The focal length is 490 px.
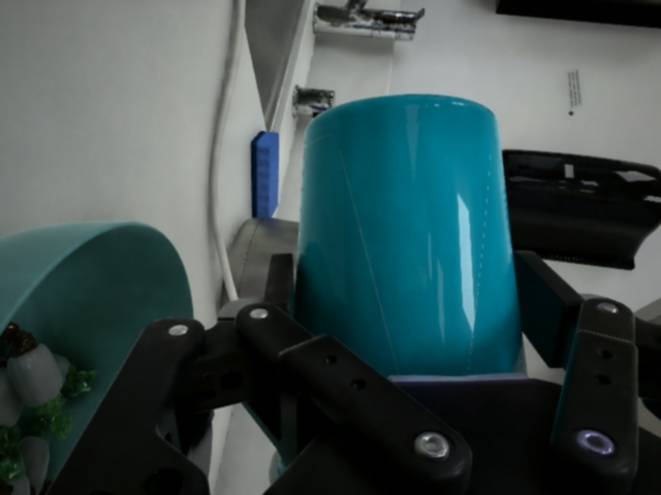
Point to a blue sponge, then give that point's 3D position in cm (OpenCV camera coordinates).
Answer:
(260, 204), at (-8.8, -5.4, 61.3)

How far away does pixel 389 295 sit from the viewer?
0.129 meters

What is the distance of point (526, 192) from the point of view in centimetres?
68.3

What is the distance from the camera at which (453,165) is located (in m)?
0.135

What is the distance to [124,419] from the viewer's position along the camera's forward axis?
0.281ft

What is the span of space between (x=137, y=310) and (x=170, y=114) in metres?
0.163

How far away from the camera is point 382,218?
13.3 centimetres

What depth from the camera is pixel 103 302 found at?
0.243 metres

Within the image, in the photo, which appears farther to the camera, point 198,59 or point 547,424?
point 198,59

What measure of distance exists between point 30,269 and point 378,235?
9.4 cm

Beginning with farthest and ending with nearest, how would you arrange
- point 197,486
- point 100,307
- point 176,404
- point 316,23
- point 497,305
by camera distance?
1. point 316,23
2. point 100,307
3. point 497,305
4. point 176,404
5. point 197,486

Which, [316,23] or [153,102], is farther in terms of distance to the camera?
[316,23]

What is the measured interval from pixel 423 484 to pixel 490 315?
70mm

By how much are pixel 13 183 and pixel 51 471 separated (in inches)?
5.52

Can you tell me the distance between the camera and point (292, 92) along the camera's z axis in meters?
0.788

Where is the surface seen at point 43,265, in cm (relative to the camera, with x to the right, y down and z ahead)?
(-7.8, 0.5, 13.3)

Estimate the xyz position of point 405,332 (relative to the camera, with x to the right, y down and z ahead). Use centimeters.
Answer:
(2.0, 2.2, 12.7)

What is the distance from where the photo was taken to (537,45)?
94.7cm

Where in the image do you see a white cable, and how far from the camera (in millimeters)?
(213,172), 443 millimeters
